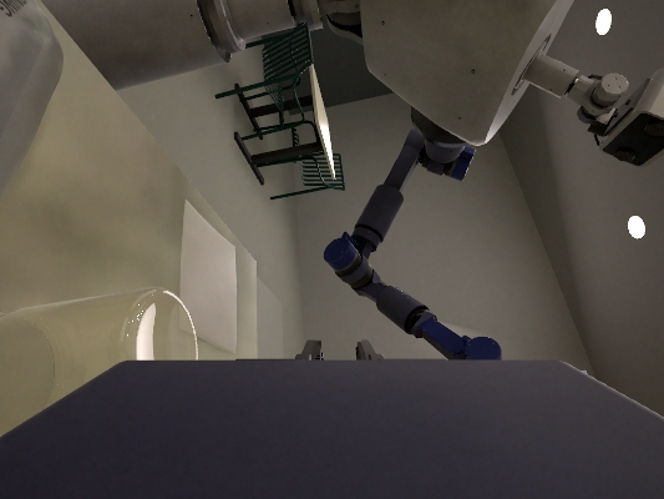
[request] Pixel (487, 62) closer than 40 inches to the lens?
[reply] Yes
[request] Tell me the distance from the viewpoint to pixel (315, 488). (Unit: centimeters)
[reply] Roughly 6.2 centimeters
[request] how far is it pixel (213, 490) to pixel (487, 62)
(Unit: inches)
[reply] Roughly 22.3 inches
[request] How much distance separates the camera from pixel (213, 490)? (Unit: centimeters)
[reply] Roughly 6.1 centimeters
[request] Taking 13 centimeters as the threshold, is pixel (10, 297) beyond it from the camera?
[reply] Yes
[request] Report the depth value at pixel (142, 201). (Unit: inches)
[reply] Roughly 20.3 inches
